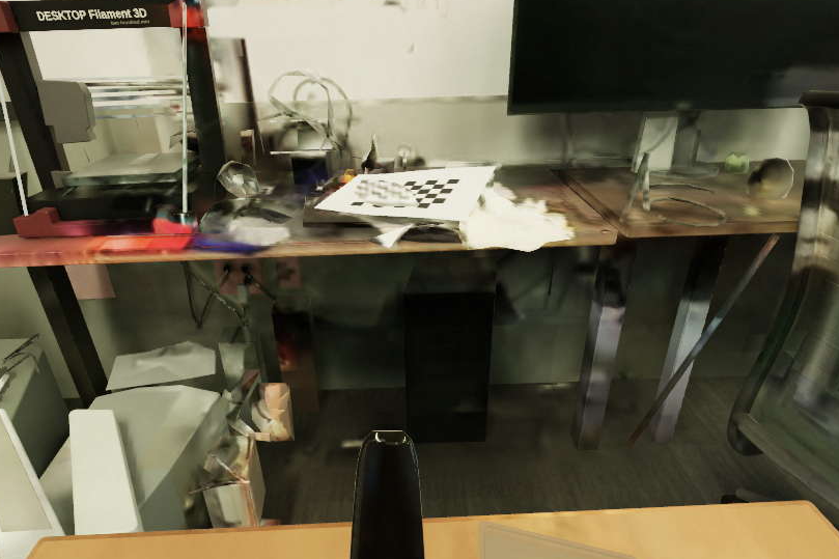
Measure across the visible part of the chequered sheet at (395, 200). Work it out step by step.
True size ≈ 35.4 cm
Endpoints: (319, 203), (491, 197)
Size in the image = √((491 - 319)² + (203 - 197)²) = 172 px
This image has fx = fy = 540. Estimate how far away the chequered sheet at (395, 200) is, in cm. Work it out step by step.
Depth = focal length · true size / size in the image = 540 · 35.4 / 172 = 111.1 cm
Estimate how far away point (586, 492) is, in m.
1.423
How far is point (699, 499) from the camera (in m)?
1.392
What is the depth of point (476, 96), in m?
1.418
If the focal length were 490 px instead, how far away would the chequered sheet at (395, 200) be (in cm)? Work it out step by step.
Depth = focal length · true size / size in the image = 490 · 35.4 / 172 = 100.8 cm
